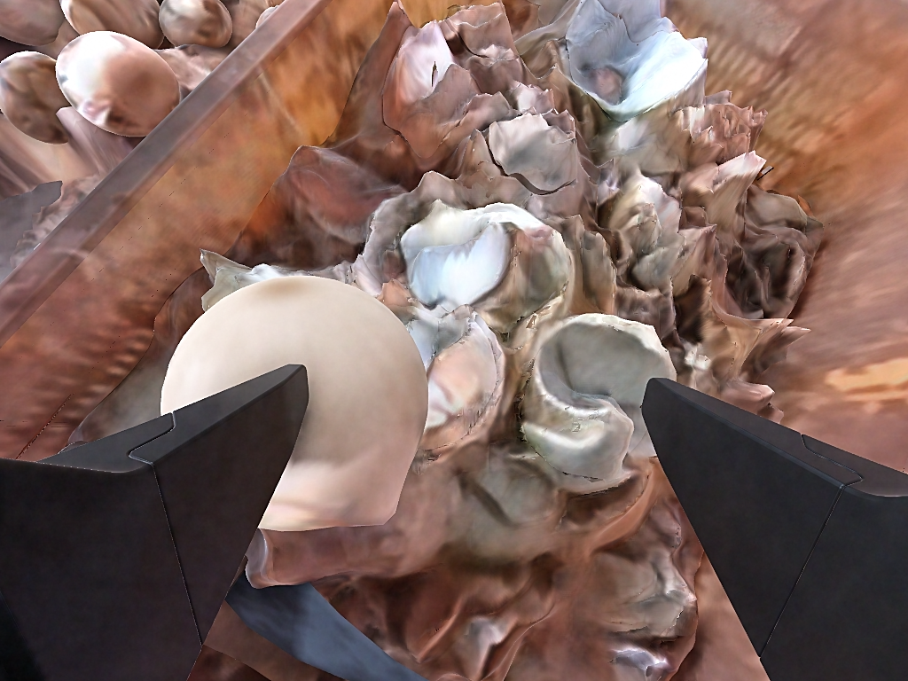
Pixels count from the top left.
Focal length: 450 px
Operator: In which lateral direction, left or right, does pixel (428, 461) sit relative to the gripper?
Robot: left
Operator: Aligning with pixel (486, 447). Lateral correction? Vertical correction (millimeters)? Positive means right and up.
Robot: [11, -83]
Operator: Based on the wrist camera, what up or down move of the end effector aligns it with pixel (428, 461) (millimeters)? Positive means up.
Robot: -66
Operator: Relative to the gripper, how far over to the left or right is pixel (97, 320) (millimeters)? Count right as positive.
Robot: -175
Operator: Along the direction of approach, how far does pixel (428, 461) lie ahead of the tips (millimeters)?
Robot: 56
Operator: Advance the TCP 60 millimetres along its approach direction: would it remain short of pixel (97, 320)? Yes or no?
Robot: Yes.
